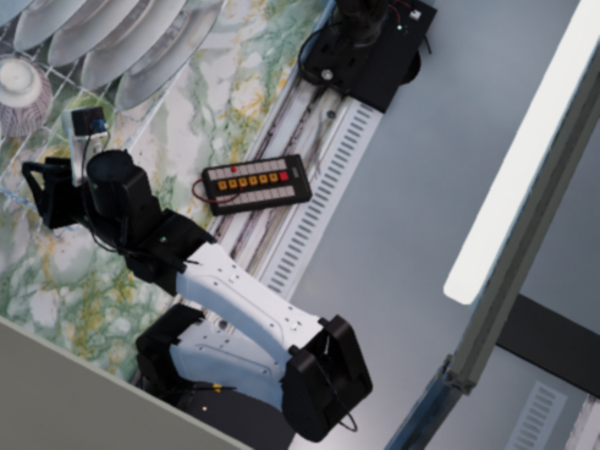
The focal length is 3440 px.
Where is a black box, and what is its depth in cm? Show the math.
Pixel: (278, 175)
Edge pixels: (247, 161), (254, 210)
Apparent size = √((254 − 247)² + (210 − 161)²) = 49 px
Actual size ≈ 6.6 cm
Distance from the camera = focal length × actual size ÷ apparent size = 3440 × 6.6 ÷ 49 = 463.3 cm
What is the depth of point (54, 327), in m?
4.295
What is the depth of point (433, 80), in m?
4.583
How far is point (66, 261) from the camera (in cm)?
434.3
